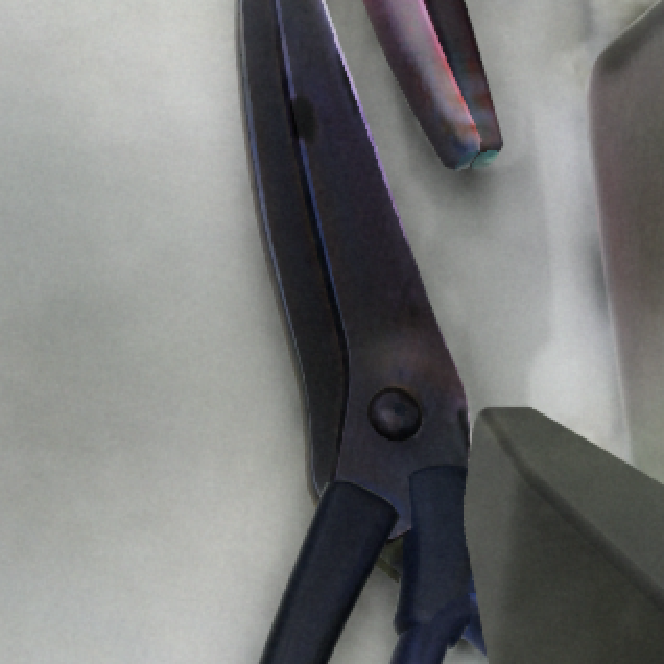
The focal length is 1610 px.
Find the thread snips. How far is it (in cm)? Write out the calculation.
Position in the image: (433, 65)
Edges: (380, 46), (469, 16)
Size in pixels = √((469 - 380)² + (46 - 16)²) = 94 px
Real size ≈ 1.7 cm
Distance = focal length · real size / size in pixels = 1610 · 1.7 / 94 = 29.1 cm
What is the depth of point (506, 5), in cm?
31.4
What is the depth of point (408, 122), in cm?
29.9
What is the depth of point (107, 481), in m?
0.26
